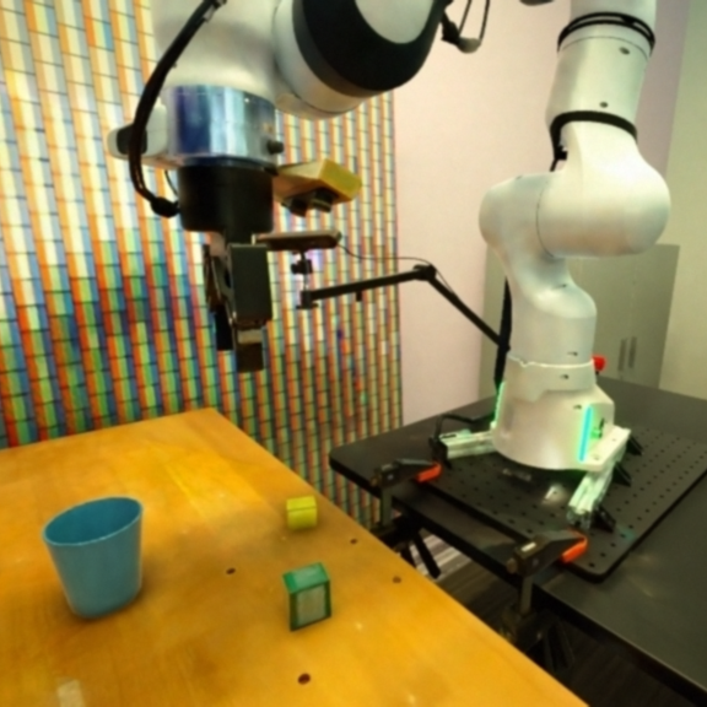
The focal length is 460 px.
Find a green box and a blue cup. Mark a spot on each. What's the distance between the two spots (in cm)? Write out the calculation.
Green box: pixel (316, 597), depth: about 41.0 cm
Blue cup: pixel (101, 555), depth: about 39.9 cm
Offset in the image plane: about 19.0 cm
Depth offset = 41.0 - 39.9 = 1.1 cm
Distance = sqrt(offset in the image plane^2 + depth offset^2) = sqrt(19.0^2 + 1.1^2) = 19.0 cm
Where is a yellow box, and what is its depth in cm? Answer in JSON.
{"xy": [307, 506], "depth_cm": 54.8}
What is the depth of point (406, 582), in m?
0.469
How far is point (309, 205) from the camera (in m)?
0.453
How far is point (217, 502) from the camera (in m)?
0.606
